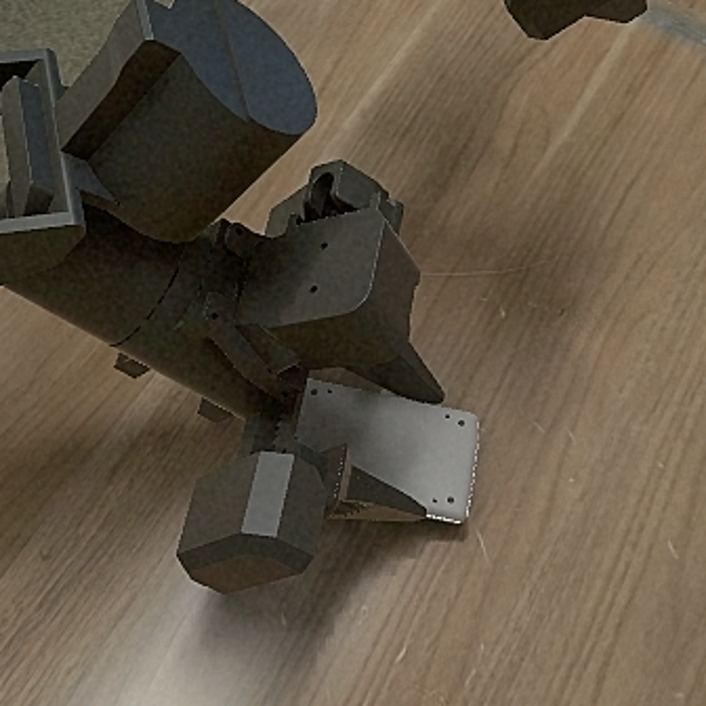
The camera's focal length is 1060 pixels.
- Depth to the spot at [26, 564], please. Answer in inches.
- About 18.1 in
- Are the camera and the spot at [43, 120] separated by more than 9 in? (Y/N)
- Y
- depth of the spot at [494, 372]
Answer in inches.
- About 20.8 in
